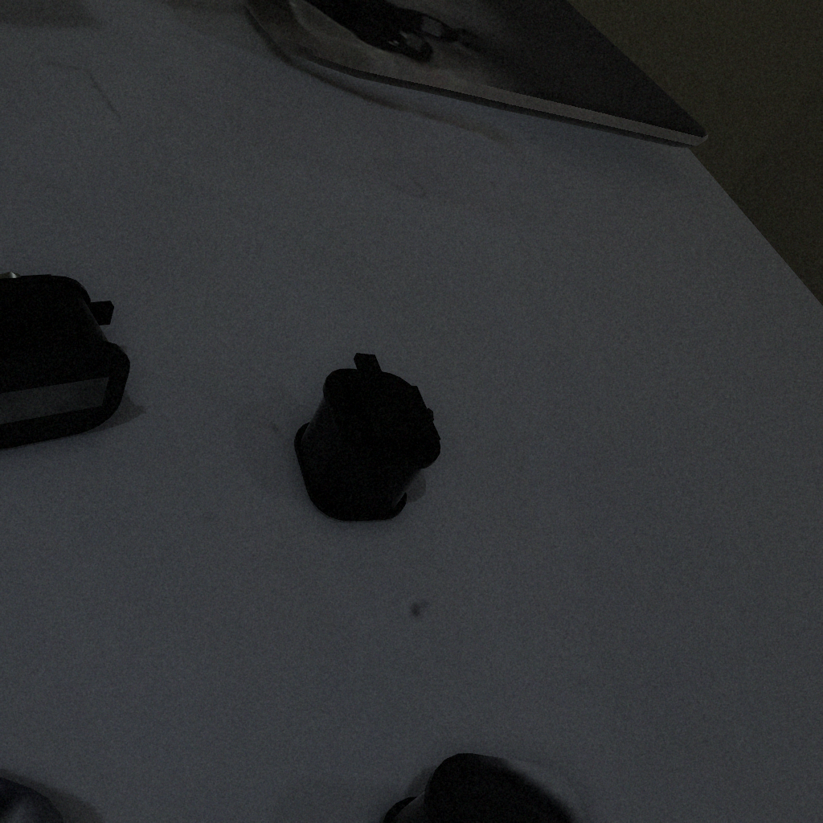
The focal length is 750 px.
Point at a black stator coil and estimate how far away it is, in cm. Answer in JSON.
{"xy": [385, 436], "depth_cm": 15.6}
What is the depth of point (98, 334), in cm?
14.2
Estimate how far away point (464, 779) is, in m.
0.113
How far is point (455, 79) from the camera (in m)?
0.349
